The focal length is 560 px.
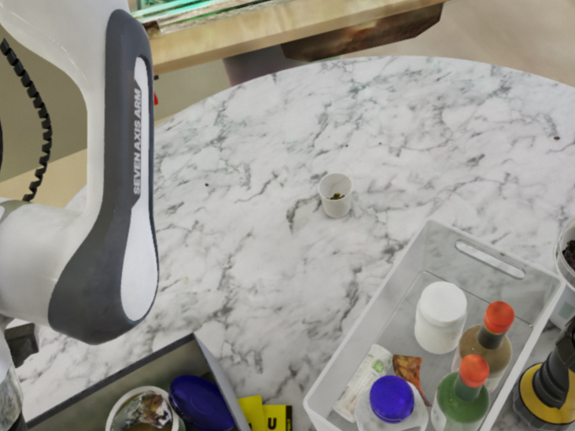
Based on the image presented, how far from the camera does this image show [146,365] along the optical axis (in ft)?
2.007

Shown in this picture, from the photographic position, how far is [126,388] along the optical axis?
2.071 ft

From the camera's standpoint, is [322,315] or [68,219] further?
[322,315]

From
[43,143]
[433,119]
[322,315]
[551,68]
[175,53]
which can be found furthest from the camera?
[43,143]

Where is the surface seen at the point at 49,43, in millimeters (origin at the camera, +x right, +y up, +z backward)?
(-179, 129, -414)

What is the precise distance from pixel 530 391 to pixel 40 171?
1.920 feet

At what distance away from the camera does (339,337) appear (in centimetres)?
70.6

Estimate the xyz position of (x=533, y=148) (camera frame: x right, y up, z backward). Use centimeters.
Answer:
(34.6, 9.5, -81.5)

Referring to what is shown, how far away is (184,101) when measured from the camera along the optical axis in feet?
6.533

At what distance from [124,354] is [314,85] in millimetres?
523

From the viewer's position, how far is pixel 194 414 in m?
0.615

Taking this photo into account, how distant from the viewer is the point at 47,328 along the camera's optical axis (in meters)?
0.771

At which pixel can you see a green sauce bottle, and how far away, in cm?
(452,407), 53.9 cm

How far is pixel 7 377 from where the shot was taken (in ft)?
1.388

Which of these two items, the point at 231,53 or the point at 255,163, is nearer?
the point at 255,163

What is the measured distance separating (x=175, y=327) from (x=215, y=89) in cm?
139.8

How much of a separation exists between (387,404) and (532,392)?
170 millimetres

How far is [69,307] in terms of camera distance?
397mm
